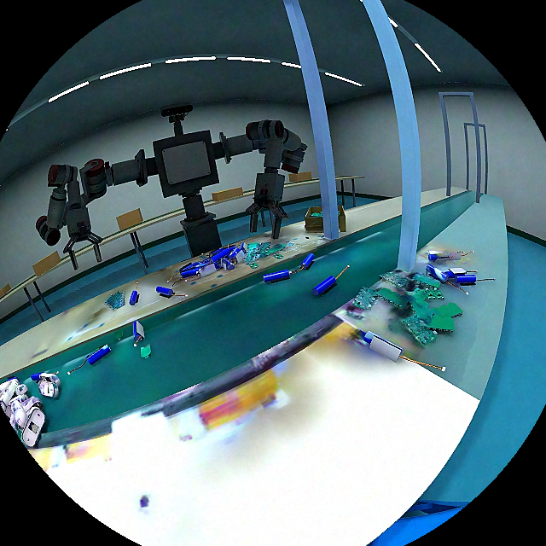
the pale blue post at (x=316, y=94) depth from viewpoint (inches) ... 19.5
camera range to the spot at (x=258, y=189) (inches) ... 23.9
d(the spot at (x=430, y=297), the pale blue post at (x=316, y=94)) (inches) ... 26.7
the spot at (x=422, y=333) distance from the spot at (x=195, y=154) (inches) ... 40.6
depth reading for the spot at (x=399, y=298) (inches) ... 15.0
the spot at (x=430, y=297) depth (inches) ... 14.2
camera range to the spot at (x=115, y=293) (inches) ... 23.8
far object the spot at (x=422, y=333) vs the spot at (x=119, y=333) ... spot at (x=119, y=333)
